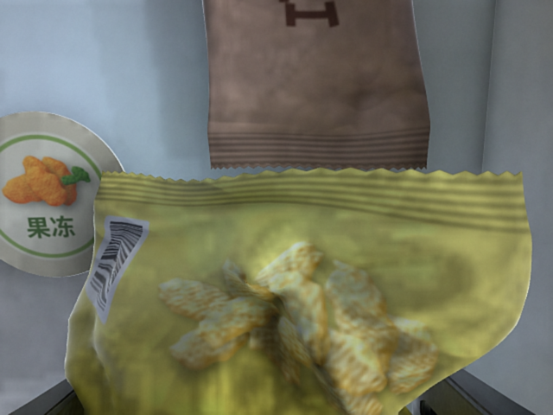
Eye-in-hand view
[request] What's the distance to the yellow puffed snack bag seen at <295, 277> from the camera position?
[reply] Approximately 5.0 centimetres.
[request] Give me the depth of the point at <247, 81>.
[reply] Approximately 9.9 centimetres.
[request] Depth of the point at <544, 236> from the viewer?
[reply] Approximately 10.8 centimetres.
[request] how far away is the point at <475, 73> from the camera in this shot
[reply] Approximately 12.6 centimetres.
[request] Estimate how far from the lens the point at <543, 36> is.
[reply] Approximately 10.2 centimetres.
